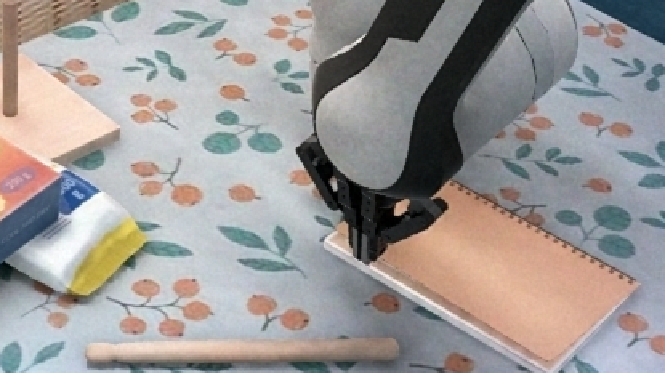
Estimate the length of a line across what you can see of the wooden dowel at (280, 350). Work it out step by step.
Actual size ≈ 23.5 cm
Edge pixels: (85, 353), (398, 349)
Apparent size = sqrt((398 - 85)^2 + (353 - 349)^2) = 313 px
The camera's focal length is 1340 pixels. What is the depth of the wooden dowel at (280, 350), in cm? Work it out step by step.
Distance = focal length * actual size / apparent size = 1340 * 23.5 / 313 = 100.6 cm
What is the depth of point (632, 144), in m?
1.268
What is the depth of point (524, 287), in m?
1.077
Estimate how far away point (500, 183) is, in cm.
120.6
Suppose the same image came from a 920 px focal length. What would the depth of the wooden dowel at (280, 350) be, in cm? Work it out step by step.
Distance = focal length * actual size / apparent size = 920 * 23.5 / 313 = 69.1 cm
